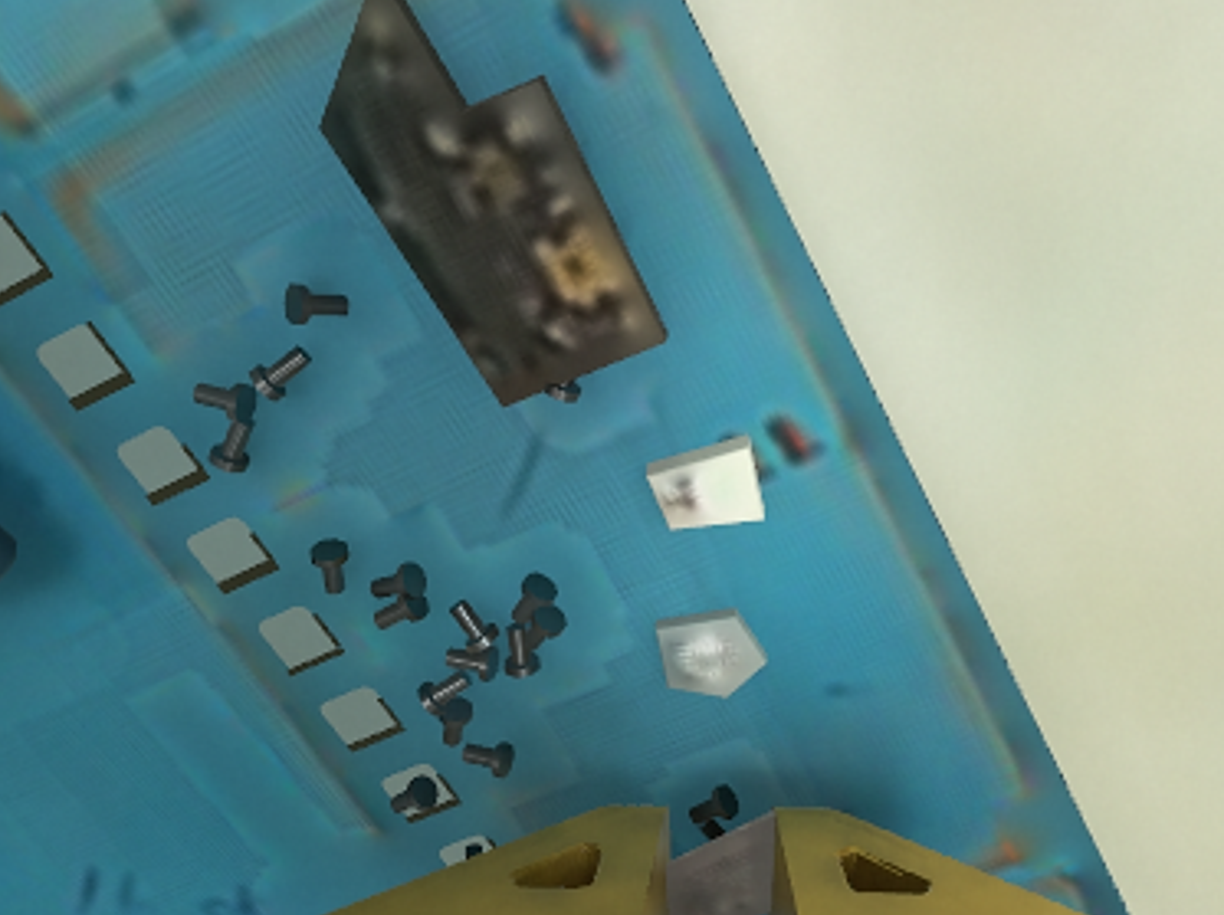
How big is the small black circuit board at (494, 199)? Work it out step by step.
True size ≈ 2.7 cm
Endpoints: (364, 0), (604, 366)
Apparent size = √((604 - 364)² + (366 - 0)²) = 438 px
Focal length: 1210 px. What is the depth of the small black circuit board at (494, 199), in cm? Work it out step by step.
Depth = focal length × true size / apparent size = 1210 × 2.7 / 438 = 7.5 cm
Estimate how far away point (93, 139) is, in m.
0.077
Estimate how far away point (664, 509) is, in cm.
8.6
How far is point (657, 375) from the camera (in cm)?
8.4
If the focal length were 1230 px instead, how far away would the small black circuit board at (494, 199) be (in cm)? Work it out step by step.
Depth = focal length × true size / apparent size = 1230 × 2.7 / 438 = 7.6 cm
